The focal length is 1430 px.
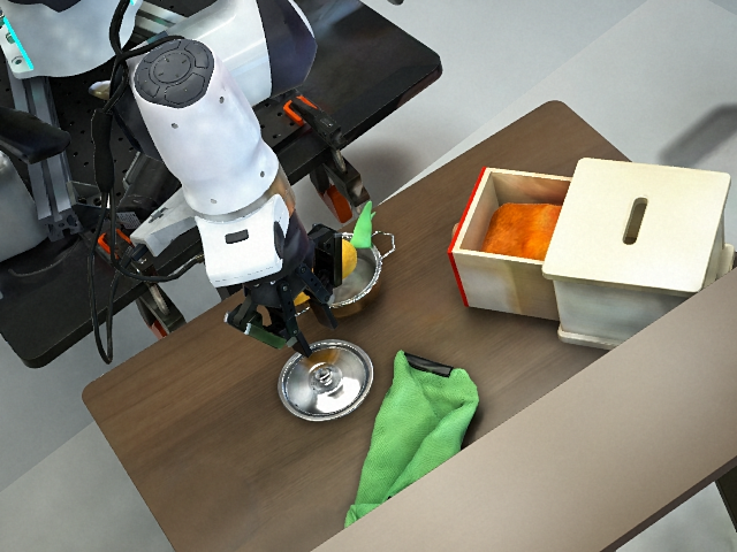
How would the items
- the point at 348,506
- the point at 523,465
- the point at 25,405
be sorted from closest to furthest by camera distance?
1. the point at 523,465
2. the point at 348,506
3. the point at 25,405

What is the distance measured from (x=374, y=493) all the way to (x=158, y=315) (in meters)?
0.391

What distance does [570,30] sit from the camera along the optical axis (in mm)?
2726

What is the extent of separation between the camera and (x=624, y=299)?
4.376ft

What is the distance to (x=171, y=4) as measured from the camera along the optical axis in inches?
72.96

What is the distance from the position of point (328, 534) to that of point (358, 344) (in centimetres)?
21.7

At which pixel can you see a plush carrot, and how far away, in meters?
(362, 232), 1.504 meters

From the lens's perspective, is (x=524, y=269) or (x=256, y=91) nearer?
(x=256, y=91)

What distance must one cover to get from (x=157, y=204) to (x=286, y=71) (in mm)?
379

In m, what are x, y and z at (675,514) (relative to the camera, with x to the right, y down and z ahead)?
(0.441, 0.344, 2.053)

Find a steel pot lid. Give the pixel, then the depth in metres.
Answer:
(342, 378), 1.438 metres

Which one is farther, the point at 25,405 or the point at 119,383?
the point at 25,405

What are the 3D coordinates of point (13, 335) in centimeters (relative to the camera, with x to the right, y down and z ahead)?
(-39.0, 6.5, 156.9)

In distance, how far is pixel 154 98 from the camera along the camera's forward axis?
1146 mm

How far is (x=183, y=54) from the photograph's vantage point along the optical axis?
116.2 cm

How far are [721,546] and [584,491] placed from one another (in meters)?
0.926

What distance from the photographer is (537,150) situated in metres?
1.582

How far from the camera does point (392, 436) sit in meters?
1.375

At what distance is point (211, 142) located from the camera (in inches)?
45.77
